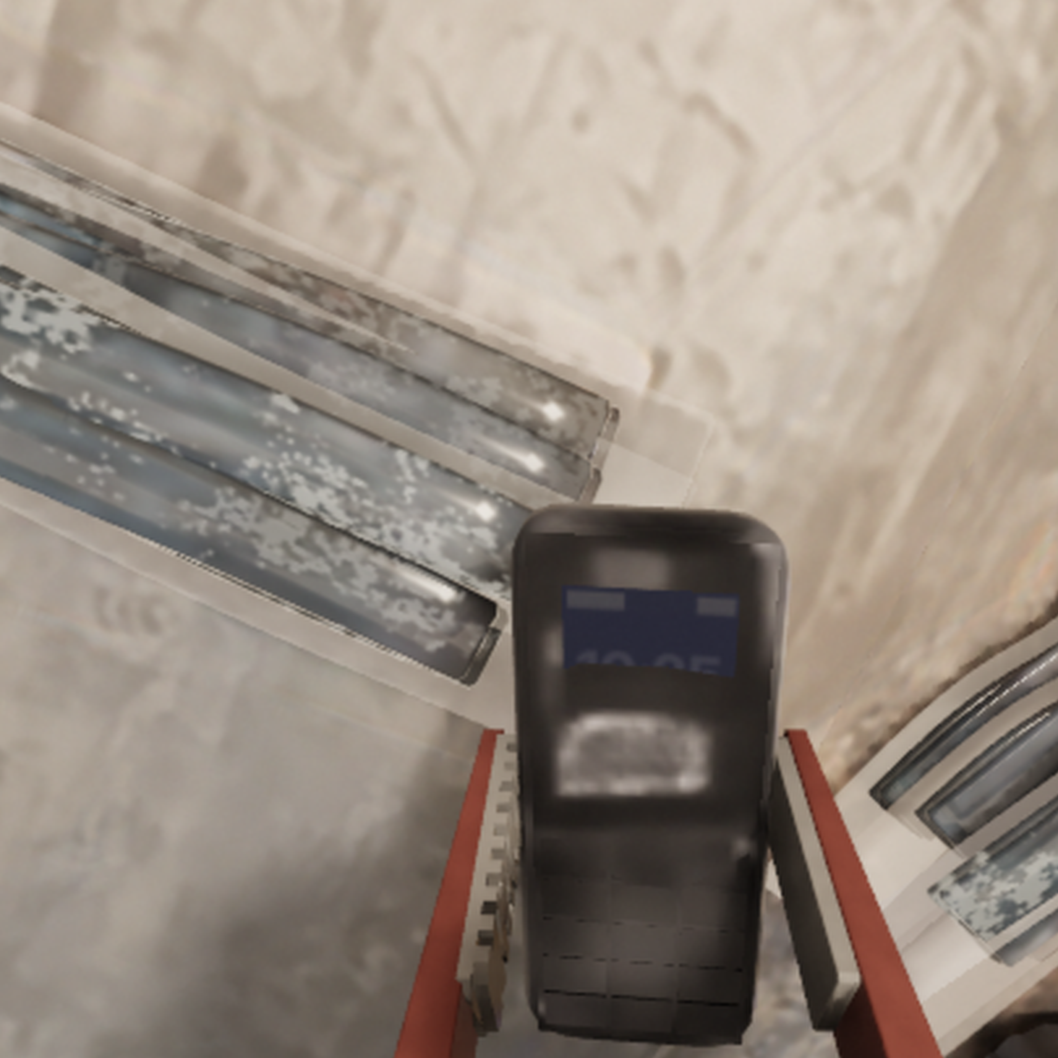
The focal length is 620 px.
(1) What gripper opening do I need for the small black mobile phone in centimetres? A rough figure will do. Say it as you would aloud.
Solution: Five centimetres
